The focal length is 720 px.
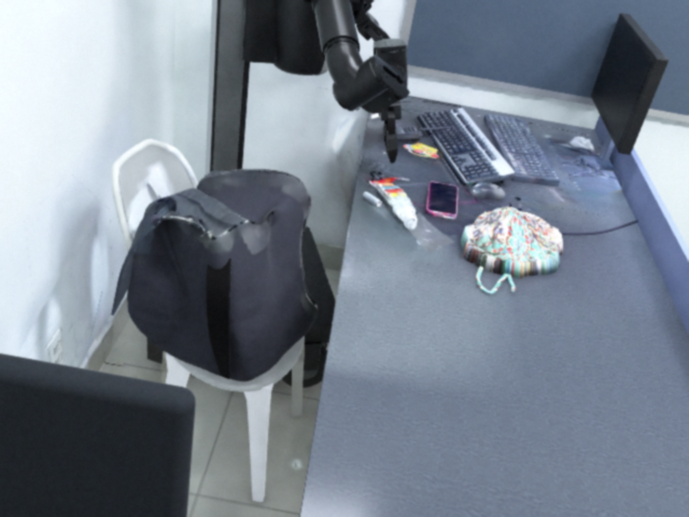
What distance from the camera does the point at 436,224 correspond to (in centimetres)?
184.7

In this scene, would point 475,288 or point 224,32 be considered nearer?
point 475,288

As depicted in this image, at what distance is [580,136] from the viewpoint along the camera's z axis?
98.09 inches

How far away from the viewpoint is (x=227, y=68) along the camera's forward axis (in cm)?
191.5

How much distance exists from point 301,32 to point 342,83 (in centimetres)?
36.9

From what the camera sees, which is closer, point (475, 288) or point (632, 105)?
point (475, 288)

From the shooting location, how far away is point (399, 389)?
1330 millimetres

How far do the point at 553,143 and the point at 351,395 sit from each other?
1443 mm

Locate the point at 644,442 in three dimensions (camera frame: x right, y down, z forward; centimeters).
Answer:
(54.5, 33.4, 131.1)

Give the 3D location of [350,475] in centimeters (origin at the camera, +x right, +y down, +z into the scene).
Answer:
(0.9, 34.7, 115.1)

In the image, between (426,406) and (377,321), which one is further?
(377,321)

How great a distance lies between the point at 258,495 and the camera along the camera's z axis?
2009 mm

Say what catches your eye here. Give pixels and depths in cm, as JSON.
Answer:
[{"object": "phone", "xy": [439, 203], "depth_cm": 191.4}, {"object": "multicoloured printed fabric", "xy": [509, 235], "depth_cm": 171.7}, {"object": "computer mouse", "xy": [479, 186], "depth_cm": 199.0}, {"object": "black backpack", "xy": [221, 255], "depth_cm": 156.0}]

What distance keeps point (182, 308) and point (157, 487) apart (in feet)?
2.104

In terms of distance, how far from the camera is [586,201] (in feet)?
6.823

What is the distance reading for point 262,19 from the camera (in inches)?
72.72

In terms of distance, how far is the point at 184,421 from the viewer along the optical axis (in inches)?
40.77

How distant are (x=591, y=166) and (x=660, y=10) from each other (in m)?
0.553
